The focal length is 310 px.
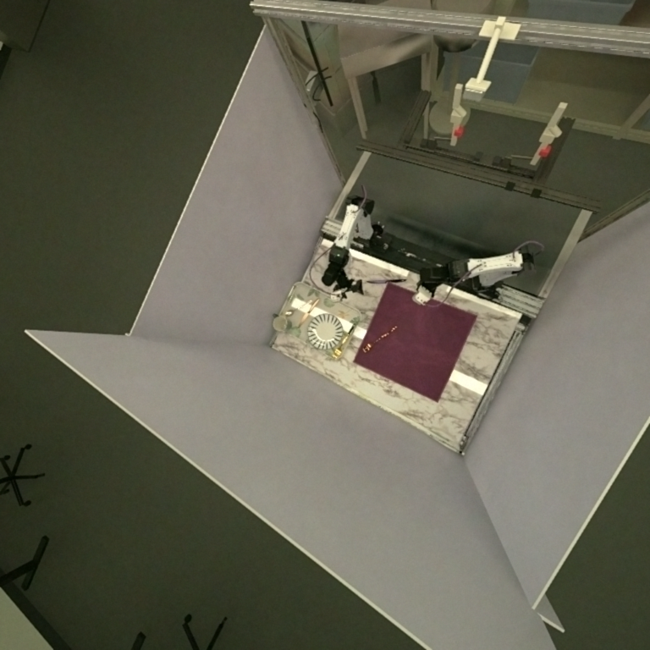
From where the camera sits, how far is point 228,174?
3.469ft

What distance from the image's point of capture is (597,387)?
2.609ft

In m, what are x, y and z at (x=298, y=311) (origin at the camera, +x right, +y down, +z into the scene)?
(-0.156, -0.082, 1.822)

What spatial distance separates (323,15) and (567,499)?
1.319m

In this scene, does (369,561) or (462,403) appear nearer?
(369,561)

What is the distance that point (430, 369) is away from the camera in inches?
62.56

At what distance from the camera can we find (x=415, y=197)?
1.684 metres

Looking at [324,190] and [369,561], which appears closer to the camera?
[369,561]

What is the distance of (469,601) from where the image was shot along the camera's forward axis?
56.0cm

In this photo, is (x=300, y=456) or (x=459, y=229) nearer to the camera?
(x=300, y=456)

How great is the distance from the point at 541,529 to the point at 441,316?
1018 millimetres

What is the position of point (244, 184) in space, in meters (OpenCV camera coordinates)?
(-0.296, -0.513, 1.140)

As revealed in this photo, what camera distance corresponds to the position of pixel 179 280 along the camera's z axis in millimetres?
1064

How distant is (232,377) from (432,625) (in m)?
0.819

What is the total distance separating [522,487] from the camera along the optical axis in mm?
886

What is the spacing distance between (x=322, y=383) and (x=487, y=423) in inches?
31.33

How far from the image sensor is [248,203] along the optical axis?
3.943 ft
